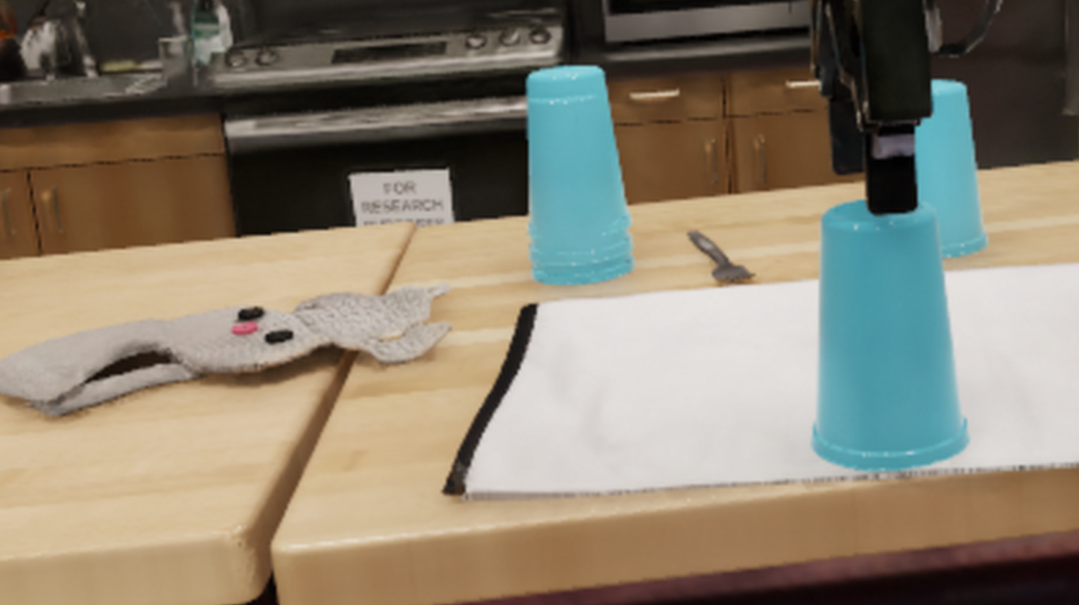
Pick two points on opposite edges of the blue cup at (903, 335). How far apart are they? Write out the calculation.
Real size ~ 6.1 cm
Opposite edges: (819, 335), (952, 335)
Size in pixels = 952 - 819 = 133 px
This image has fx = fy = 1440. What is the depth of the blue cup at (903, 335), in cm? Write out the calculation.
Distance from the camera = focal length * real size / size in pixels = 1440 * 6.1 / 133 = 66.0 cm
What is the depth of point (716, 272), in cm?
100.0
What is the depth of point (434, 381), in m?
0.835
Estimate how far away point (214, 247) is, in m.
1.211
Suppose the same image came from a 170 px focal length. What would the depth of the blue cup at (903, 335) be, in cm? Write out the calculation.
Distance from the camera = focal length * real size / size in pixels = 170 * 6.1 / 133 = 7.8 cm
